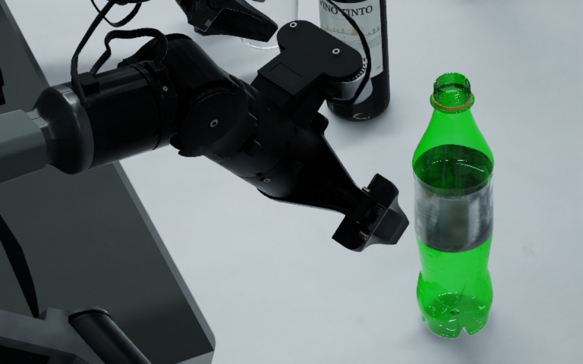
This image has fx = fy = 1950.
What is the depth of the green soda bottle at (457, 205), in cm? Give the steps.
Real size ≈ 6.2 cm
Endpoints: (413, 205), (493, 205)
Size in the image = 493 − 413 = 80 px
Depth = focal length × real size ÷ size in the image = 1950 × 6.2 ÷ 80 = 151.1 cm
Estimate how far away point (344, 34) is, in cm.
175.4
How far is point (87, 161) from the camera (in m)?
1.21
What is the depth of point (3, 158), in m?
1.18
